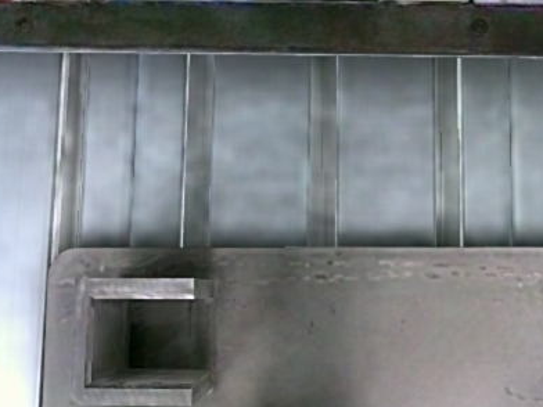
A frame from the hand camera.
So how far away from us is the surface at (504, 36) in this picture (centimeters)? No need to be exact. 21 centimeters
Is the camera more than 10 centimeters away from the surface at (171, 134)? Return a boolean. true
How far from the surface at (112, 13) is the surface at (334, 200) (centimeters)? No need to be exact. 9 centimeters
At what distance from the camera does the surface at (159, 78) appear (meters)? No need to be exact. 0.23 meters
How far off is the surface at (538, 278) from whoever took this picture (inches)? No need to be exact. 8 inches
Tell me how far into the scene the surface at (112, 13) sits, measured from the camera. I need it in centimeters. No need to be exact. 21 centimeters
